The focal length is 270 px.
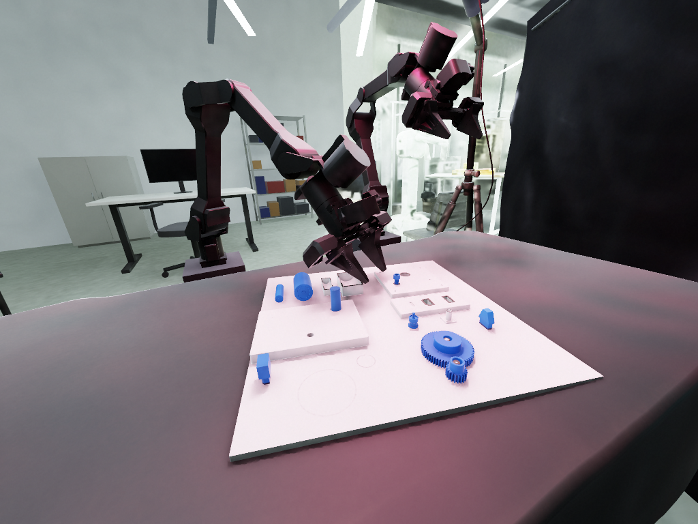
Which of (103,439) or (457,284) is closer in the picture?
(103,439)

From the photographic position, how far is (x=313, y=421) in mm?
250

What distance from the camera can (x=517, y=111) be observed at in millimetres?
1542

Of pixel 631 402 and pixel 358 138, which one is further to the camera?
pixel 358 138

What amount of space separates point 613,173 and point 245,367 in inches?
56.82

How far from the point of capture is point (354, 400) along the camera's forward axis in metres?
0.270

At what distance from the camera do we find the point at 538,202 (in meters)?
1.429

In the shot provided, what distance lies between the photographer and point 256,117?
1.574ft

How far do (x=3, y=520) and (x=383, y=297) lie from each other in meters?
0.439

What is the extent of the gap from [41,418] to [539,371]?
529mm

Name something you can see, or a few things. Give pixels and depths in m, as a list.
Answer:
- large blue gear (440, 356): 0.312 m
- light stand (450, 207): 1.012 m
- large blue cylinder (304, 284): 0.463 m

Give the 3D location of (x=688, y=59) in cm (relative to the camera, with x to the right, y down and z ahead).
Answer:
(101.7, -60.5, 79.8)

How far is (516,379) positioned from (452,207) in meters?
0.822

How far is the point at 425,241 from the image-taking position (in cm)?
82.4

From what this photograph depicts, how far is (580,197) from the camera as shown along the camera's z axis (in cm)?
118.8

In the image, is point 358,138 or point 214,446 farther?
point 358,138

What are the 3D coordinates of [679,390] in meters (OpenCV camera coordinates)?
(0.339, 0.132, 0.274)

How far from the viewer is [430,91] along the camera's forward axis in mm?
547
